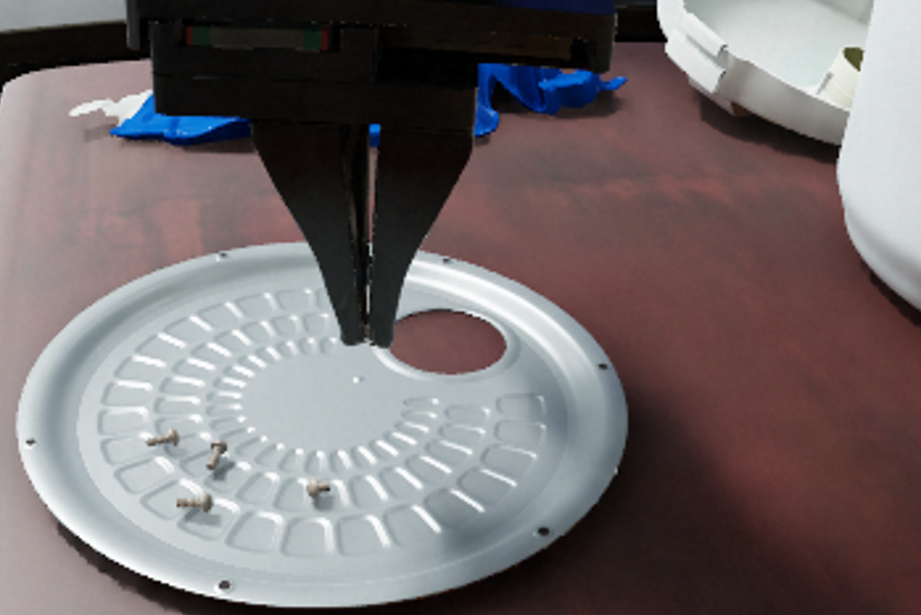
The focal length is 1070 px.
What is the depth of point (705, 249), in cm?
44.4
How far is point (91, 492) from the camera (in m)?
0.286
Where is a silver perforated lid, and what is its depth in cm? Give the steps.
Location: (238, 341)
Endpoints: (19, 426), (627, 426)
Size in the image = 627 − 19 = 608 px
Real size ≈ 18.4 cm
Depth = focal length × real size / size in the image = 1070 × 18.4 / 608 = 32.4 cm
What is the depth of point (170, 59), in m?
0.204
